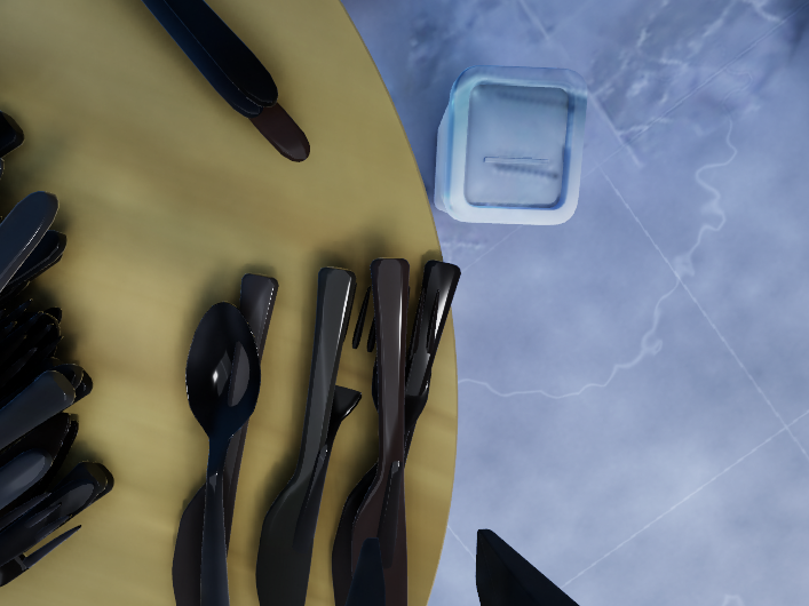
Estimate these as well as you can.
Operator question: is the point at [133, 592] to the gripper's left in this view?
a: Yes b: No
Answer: a
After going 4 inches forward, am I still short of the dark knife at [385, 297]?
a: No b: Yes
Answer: a
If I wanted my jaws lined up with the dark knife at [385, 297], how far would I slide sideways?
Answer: left by 0.2 inches
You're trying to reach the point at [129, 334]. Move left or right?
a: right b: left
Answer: b
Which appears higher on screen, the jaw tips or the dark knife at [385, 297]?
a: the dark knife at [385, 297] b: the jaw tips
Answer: a
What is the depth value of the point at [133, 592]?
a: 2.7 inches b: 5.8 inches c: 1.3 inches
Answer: b
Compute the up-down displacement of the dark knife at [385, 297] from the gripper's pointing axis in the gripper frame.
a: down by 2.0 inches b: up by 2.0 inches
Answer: b
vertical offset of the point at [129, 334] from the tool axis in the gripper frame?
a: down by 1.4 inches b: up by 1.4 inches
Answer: b
